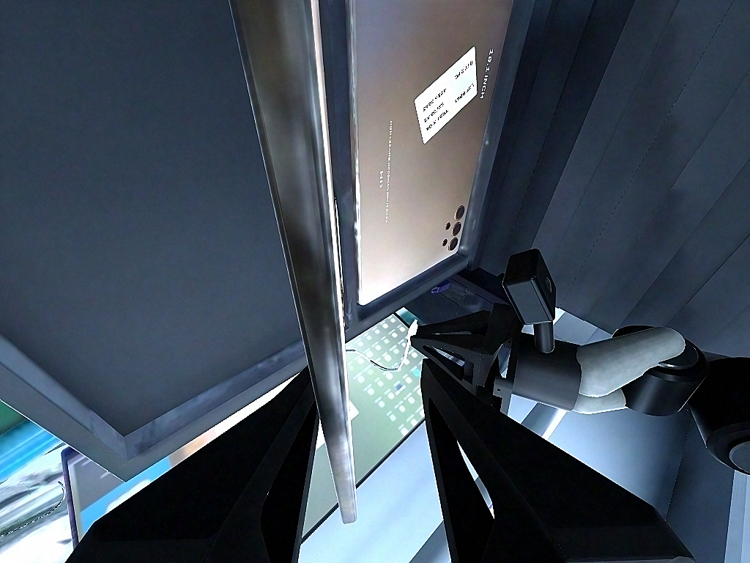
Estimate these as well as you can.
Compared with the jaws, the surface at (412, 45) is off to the right.
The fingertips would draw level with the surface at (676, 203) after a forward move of 16 cm.
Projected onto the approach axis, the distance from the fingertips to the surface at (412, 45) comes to 16 cm.
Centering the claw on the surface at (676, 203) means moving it 27 cm to the right and 4 cm up.
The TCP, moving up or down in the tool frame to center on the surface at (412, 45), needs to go 15 cm up.
